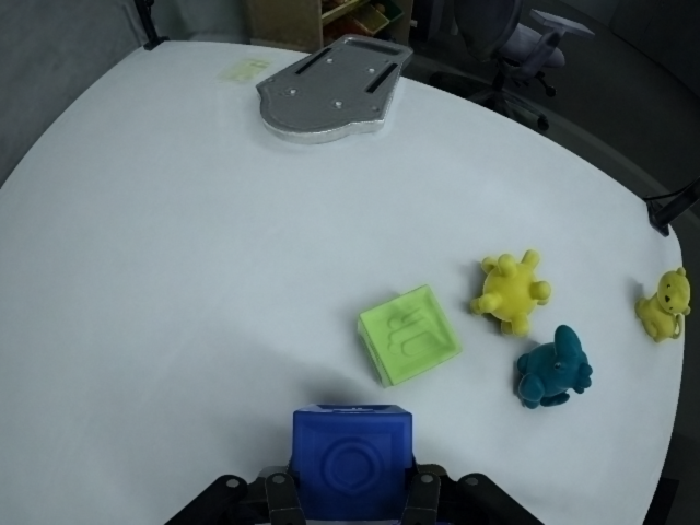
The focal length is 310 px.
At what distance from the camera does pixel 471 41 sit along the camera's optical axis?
87.9 cm

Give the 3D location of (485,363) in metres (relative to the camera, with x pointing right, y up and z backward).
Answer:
(0.117, -0.087, -0.241)

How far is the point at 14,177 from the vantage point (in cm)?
35.8

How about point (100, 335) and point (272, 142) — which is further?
point (272, 142)

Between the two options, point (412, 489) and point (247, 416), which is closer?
point (412, 489)

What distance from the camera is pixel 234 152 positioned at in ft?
1.114

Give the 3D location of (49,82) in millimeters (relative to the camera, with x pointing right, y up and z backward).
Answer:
(-656, 393, -362)

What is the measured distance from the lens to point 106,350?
0.239 meters

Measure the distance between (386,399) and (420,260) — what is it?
0.418 ft

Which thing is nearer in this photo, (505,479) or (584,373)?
(584,373)

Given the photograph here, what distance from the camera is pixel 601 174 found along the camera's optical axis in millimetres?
341

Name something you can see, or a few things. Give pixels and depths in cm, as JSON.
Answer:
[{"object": "yellow animal toy", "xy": [666, 302], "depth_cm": 20.4}, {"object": "blue cube", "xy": [333, 452], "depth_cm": 11.6}, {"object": "lime green block", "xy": [416, 333], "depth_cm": 20.0}, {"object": "grey metal plate", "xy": [354, 100], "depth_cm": 35.2}, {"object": "teal toy", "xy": [540, 374], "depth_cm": 20.3}, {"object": "chair", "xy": [497, 39], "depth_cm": 78.9}]

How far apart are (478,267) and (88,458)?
1.458ft

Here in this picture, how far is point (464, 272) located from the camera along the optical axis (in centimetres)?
27.6

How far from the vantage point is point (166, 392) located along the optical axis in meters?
0.227

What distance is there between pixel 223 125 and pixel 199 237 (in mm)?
174

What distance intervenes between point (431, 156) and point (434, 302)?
7.87 inches

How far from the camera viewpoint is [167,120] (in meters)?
0.375
